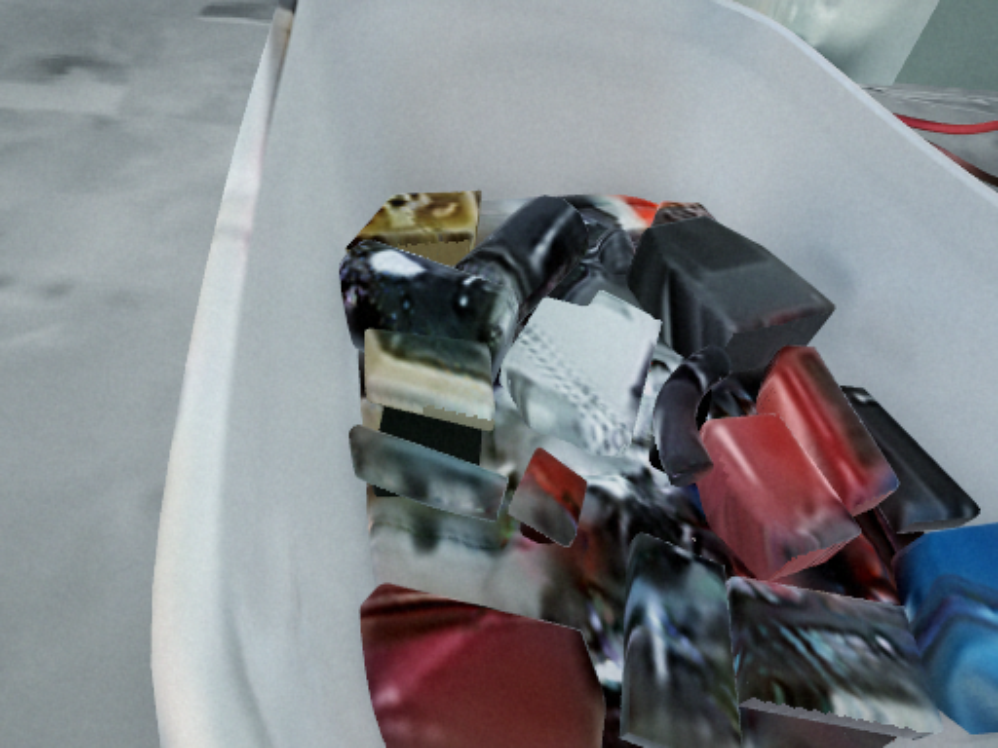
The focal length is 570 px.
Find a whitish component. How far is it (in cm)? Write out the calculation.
Pixel: (570, 394)
Edges: (516, 338), (642, 392)
Size in pixels = sqrt((642 - 516)**2 + (392 - 338)**2) = 137 px
Real size ~ 2.8 cm
Depth = focal length * real size / size in pixels = 570 * 2.8 / 137 = 11.6 cm
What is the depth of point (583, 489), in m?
0.092
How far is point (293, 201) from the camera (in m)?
0.081
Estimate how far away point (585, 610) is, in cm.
9.0
